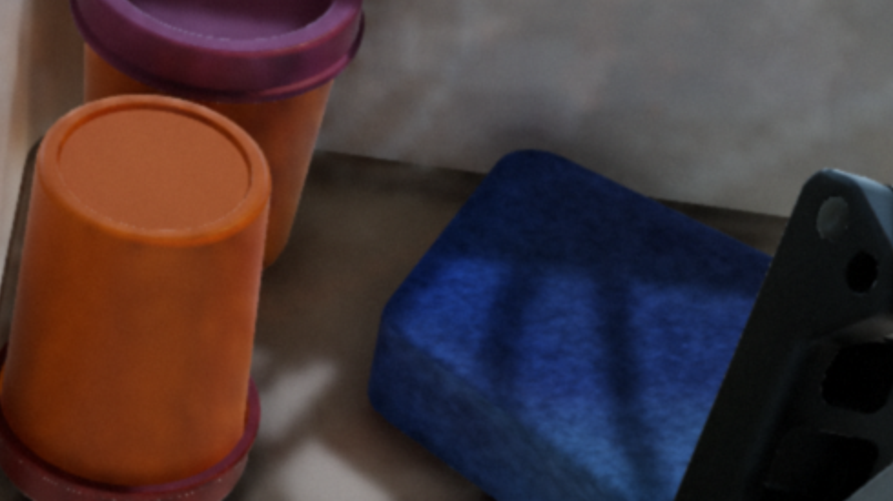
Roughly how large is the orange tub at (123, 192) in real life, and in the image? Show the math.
Physical size ≈ 6.1 cm
Opposite edges: (113, 484), (158, 96)
Size in the image = √((158 - 113)² + (484 - 96)²) = 391 px
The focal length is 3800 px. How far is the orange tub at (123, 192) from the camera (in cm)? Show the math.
Distance from the camera = focal length · physical size / size in the image = 3800 · 6.1 / 391 = 59.3 cm
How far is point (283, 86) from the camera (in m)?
0.61
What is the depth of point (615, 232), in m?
0.64
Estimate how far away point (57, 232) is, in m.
0.57
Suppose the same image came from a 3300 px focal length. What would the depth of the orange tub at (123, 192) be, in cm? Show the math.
Distance from the camera = focal length · physical size / size in the image = 3300 · 6.1 / 391 = 51.5 cm
